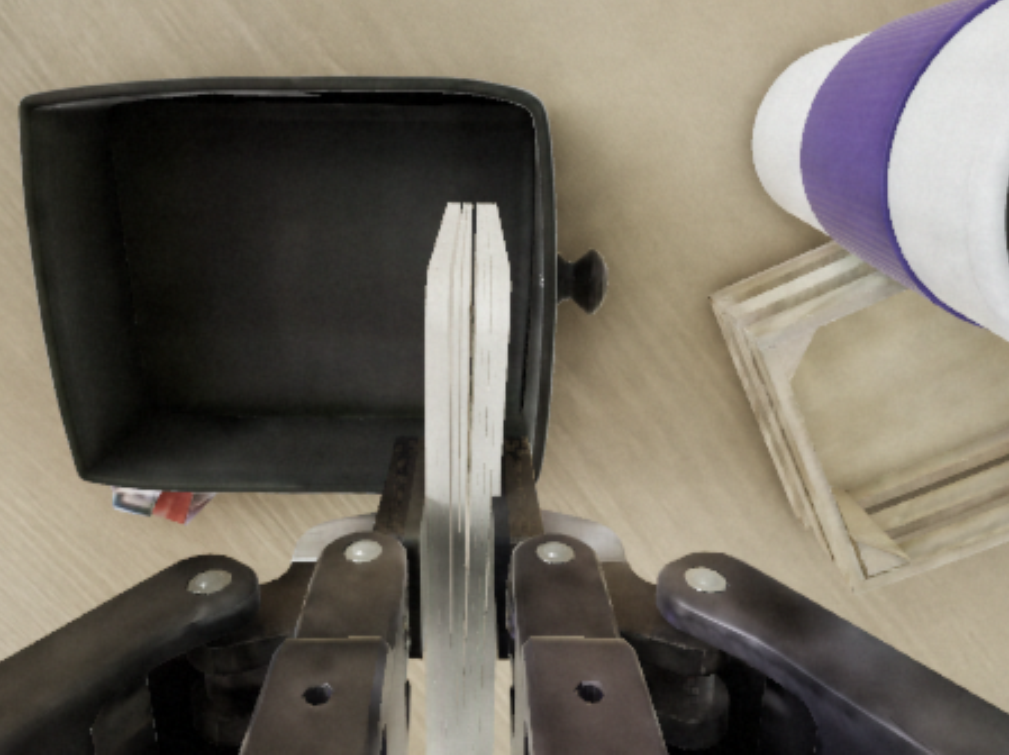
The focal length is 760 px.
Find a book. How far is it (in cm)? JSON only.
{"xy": [450, 639], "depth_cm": 13.0}
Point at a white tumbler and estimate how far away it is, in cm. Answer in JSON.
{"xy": [868, 140], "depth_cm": 18.9}
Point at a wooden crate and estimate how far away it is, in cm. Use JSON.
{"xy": [828, 317], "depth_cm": 25.2}
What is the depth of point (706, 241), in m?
0.31
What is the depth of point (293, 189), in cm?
29.2
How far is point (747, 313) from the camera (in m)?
0.28
